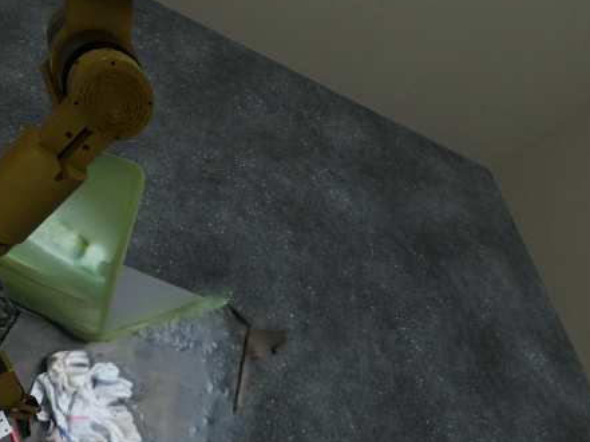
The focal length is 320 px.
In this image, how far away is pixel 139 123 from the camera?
0.294 m

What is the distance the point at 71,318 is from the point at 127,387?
196mm

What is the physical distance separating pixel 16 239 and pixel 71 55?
0.596ft

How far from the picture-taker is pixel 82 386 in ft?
1.676

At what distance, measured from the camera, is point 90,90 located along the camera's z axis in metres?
0.250

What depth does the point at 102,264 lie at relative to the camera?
1.332ft

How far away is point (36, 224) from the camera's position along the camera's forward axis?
0.265 metres

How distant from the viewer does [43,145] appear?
0.809ft

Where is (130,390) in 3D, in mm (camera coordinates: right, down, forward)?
(-387, 377, 574)

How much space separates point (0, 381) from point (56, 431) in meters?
0.275

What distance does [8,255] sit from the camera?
37.6cm

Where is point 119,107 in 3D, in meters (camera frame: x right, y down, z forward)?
(-0.176, -0.102, 0.275)

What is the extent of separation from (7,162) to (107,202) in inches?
8.82

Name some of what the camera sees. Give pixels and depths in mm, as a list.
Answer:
- white rag (75, 394): 496 mm

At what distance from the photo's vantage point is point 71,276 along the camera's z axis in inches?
16.48
